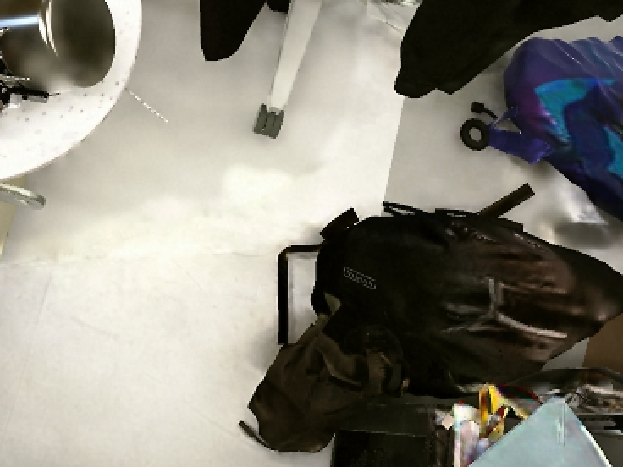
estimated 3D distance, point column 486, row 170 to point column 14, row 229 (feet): 3
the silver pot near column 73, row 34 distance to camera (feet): 3
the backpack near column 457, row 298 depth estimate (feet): 4
